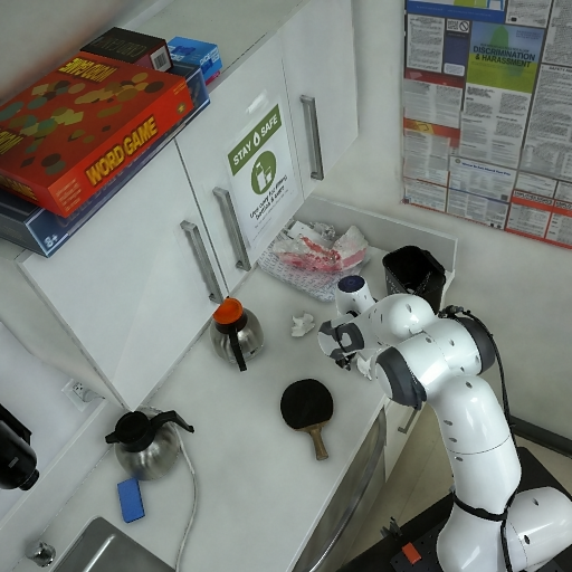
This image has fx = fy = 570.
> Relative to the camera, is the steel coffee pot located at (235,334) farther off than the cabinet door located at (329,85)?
yes
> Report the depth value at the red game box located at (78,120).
3ft
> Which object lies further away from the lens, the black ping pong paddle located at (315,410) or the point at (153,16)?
the black ping pong paddle located at (315,410)
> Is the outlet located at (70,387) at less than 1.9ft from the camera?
no
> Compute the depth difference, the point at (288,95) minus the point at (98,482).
-1ft
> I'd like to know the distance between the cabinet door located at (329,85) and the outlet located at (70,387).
3ft
